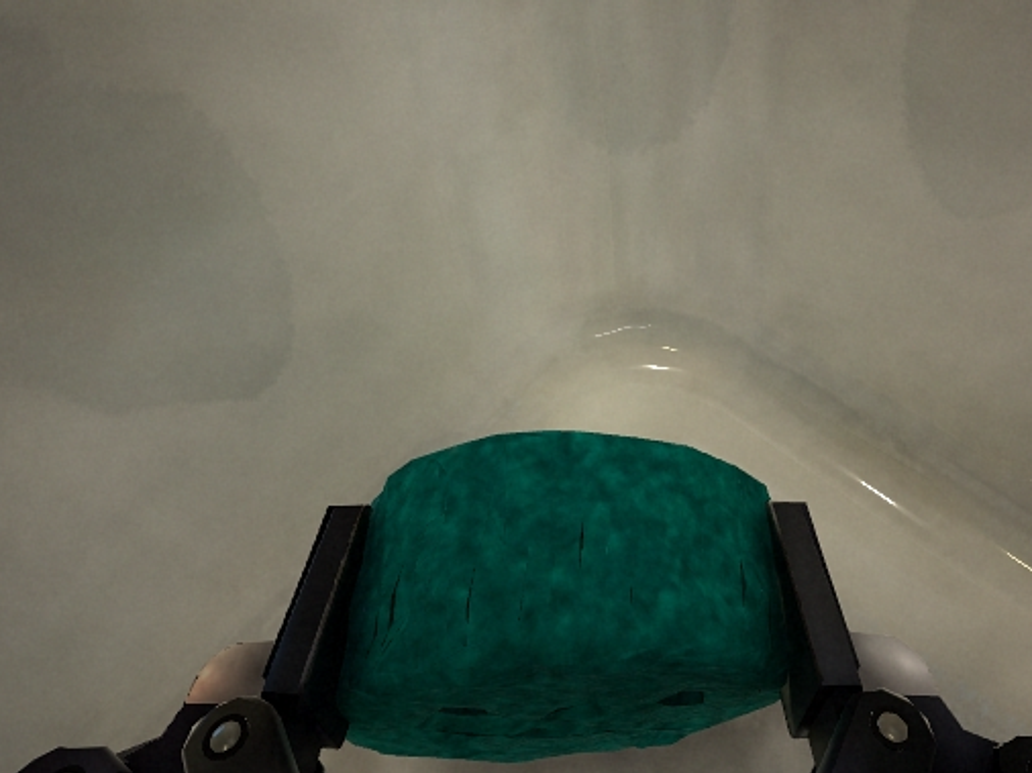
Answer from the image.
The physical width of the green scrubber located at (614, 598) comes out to 73 mm.
